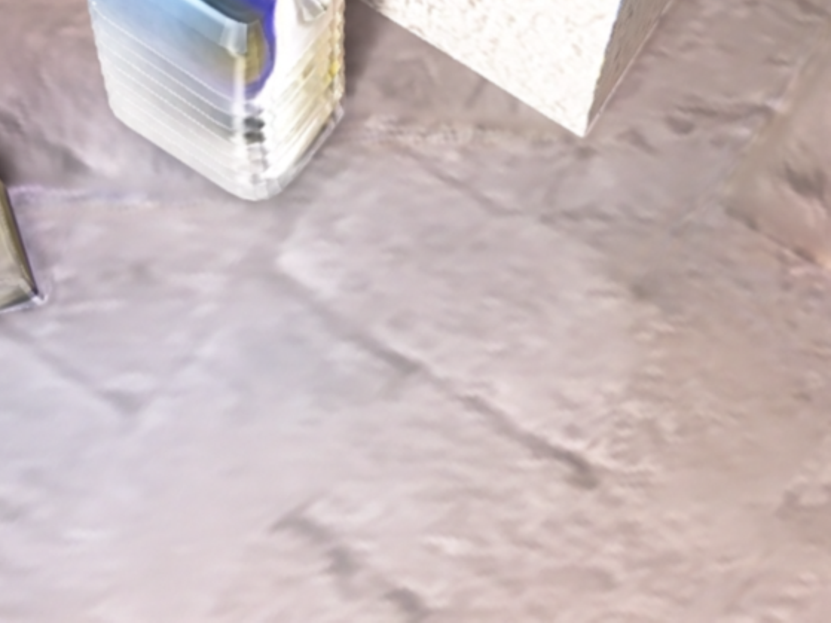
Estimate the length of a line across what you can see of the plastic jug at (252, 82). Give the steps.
True size: about 15.4 cm
Edge pixels: (104, 80), (344, 84)
Size in pixels = sqrt((344 - 104)^2 + (84 - 80)^2) = 240 px
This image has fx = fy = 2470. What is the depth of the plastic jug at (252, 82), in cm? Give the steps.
Distance from the camera = focal length * true size / size in pixels = 2470 * 15.4 / 240 = 158.5 cm
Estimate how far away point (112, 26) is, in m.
1.489
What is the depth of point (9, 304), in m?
1.563
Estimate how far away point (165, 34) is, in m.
1.444
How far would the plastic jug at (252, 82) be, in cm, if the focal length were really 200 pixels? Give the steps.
Distance from the camera = focal length * true size / size in pixels = 200 * 15.4 / 240 = 12.8 cm
